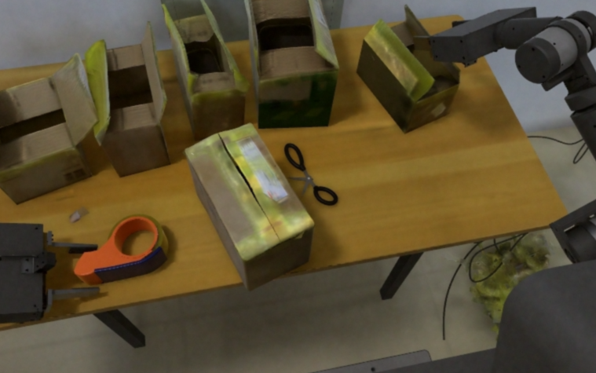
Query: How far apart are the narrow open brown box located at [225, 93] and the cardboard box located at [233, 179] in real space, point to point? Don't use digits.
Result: twenty-two centimetres
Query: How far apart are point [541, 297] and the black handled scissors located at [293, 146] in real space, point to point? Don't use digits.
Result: eighty-eight centimetres
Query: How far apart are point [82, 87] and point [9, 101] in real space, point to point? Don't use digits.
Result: sixteen centimetres
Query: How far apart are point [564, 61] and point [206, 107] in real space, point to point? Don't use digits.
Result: sixty-two centimetres
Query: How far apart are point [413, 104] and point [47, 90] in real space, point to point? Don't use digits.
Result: seventy-two centimetres
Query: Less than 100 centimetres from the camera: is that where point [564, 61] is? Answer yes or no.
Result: yes
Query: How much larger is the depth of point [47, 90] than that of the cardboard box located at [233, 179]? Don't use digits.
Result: sixteen centimetres
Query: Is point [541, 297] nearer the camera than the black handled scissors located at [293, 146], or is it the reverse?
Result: point [541, 297]
